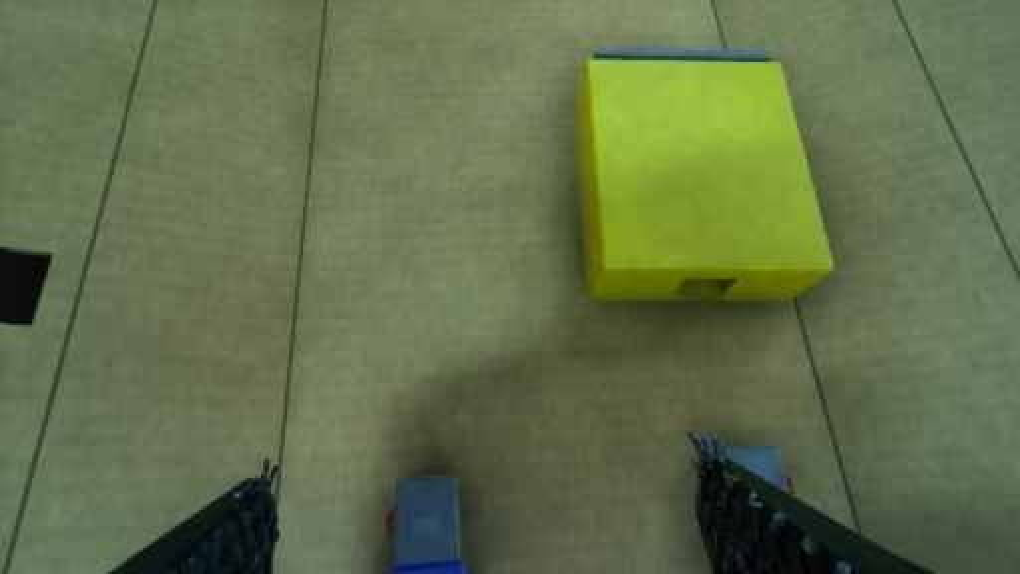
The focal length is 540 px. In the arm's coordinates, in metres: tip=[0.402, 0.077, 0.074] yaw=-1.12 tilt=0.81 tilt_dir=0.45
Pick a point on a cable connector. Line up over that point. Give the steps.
Cable connector: at (417, 499)
Where the gripper would land: (488, 502)
Gap right in the picture: about -0.017 m
Gap up in the picture: about 0.002 m
Picture right, in the arm's axes = (cos(yaw), sin(yaw)) = (cos(-1.12), sin(-1.12)) = (0.436, -0.900)
Picture up, in the arm's axes = (-sin(yaw), cos(yaw)) = (0.900, 0.436)
Move = gap right * picture right + gap up * picture up = -0.017 * (0.436, -0.900) + 0.002 * (0.900, 0.436) = (-0.006, 0.016) m
Goal = tip + move = (0.402, 0.077) + (-0.006, 0.016) = (0.396, 0.093) m
Distance to move = sqrt((-0.006)^2 + 0.016^2) = 0.017 m
Already lined up (within 0.02 m)? 0.017 < 0.02, so yes
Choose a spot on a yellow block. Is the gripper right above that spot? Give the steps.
Yellow block: at (678, 156)
Where the gripper would land: (488, 502)
Gap right in the picture: about 0.056 m
Gap up in the picture: about 0.088 m
Picture right, in the arm's axes = (cos(yaw), sin(yaw)) = (cos(-1.12), sin(-1.12)) = (0.436, -0.900)
Picture up, in the arm's axes = (-sin(yaw), cos(yaw)) = (0.900, 0.436)
Move = gap right * picture right + gap up * picture up = 0.056 * (0.436, -0.900) + 0.088 * (0.900, 0.436) = (0.104, -0.012) m
Goal = tip + move = (0.402, 0.077) + (0.104, -0.012) = (0.506, 0.065) m
Distance to move = sqrt(0.104^2 + (-0.012)^2) = 0.105 m
Lined up (within 0.02 m)? 0.105 >= 0.02, so no
